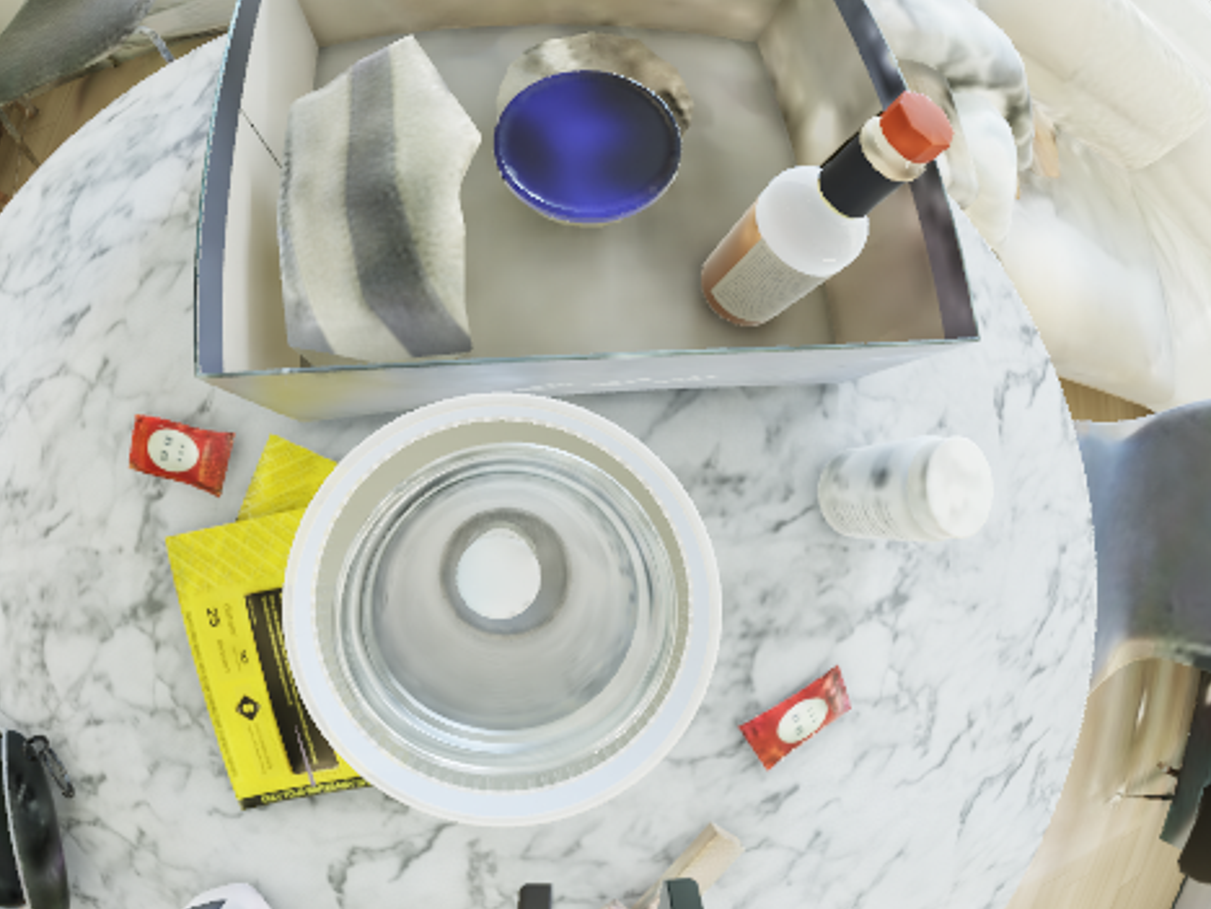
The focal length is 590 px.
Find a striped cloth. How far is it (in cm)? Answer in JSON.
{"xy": [404, 151], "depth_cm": 18.6}
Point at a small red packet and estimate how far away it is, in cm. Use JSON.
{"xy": [787, 723], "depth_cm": 30.9}
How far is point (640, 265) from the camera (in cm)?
29.3
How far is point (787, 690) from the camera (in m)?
0.316
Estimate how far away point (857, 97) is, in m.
0.221
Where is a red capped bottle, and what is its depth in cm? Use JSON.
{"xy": [785, 221], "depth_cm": 19.8}
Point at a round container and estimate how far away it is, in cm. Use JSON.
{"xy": [575, 666], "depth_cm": 21.7}
